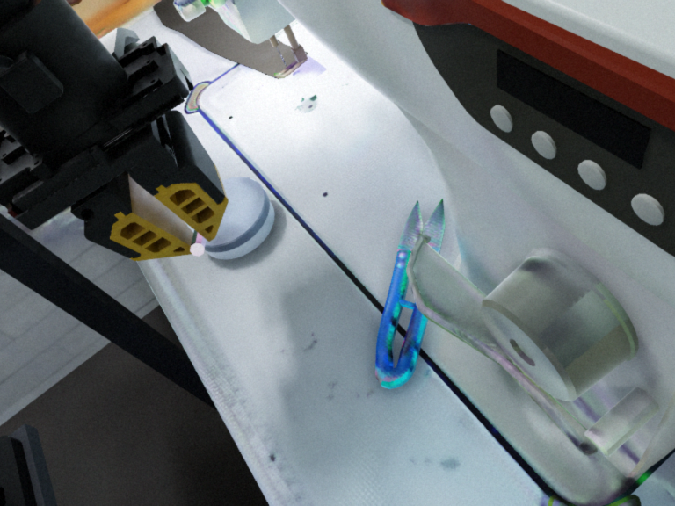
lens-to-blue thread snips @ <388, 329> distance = 350 millimeters
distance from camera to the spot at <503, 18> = 156 millimeters
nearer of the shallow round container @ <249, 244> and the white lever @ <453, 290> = the white lever
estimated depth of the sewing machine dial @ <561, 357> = 195 millimeters
